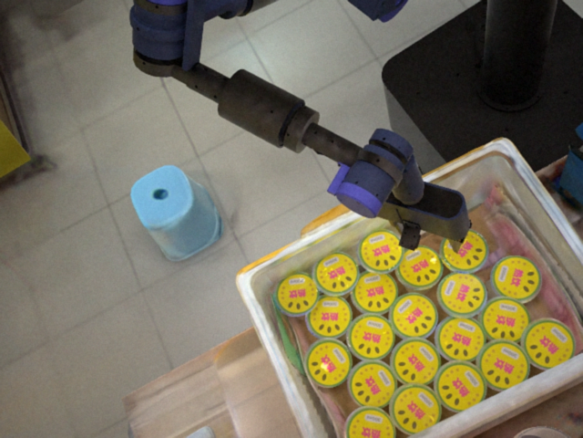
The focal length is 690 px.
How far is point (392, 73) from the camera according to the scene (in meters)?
2.063

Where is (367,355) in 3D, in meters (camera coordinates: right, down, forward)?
(0.144, 0.258, 1.301)

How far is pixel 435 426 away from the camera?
44.83 inches

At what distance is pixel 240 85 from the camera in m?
0.894

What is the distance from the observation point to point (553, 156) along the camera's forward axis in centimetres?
186.0

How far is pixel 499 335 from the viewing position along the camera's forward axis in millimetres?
1267

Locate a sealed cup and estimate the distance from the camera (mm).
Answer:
[520, 275], 1296 mm

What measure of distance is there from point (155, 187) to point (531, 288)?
1370mm

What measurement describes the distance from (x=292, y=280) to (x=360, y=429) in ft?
1.033

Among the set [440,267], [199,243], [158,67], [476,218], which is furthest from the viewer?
[199,243]

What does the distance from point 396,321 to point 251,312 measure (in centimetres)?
28.0

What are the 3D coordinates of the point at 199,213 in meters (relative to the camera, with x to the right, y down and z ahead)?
(-0.307, -0.020, 2.297)

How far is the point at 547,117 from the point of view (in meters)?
1.905

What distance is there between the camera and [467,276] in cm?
131.9

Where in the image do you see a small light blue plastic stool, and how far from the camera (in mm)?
[158, 198], 2269 mm

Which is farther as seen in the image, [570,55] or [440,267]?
[570,55]

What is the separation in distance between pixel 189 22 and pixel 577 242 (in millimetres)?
769

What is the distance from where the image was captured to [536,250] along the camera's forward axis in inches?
51.71

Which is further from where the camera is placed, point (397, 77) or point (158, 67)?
point (397, 77)
